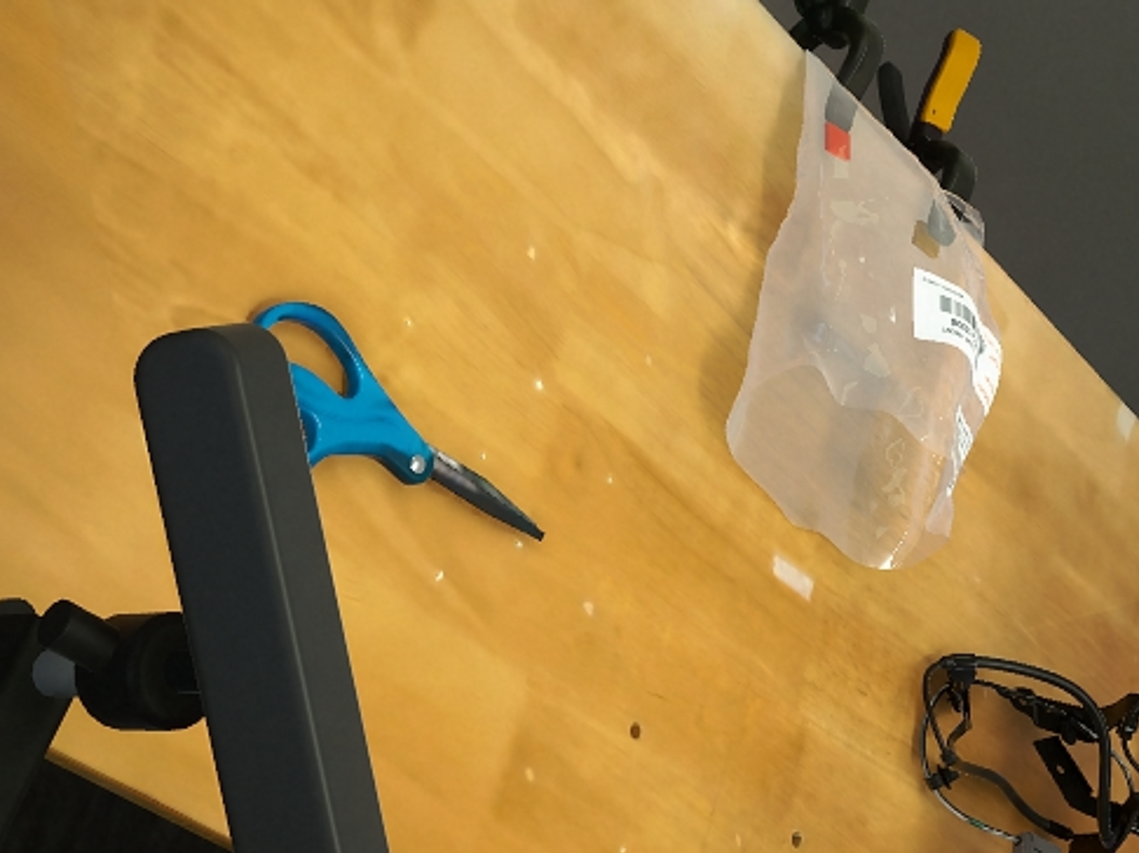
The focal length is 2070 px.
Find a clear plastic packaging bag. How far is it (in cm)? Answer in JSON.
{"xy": [847, 362], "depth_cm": 118.6}
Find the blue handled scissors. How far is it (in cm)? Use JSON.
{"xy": [371, 425], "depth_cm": 99.4}
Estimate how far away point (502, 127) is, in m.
1.091
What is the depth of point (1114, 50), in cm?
163.4
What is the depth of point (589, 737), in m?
1.112
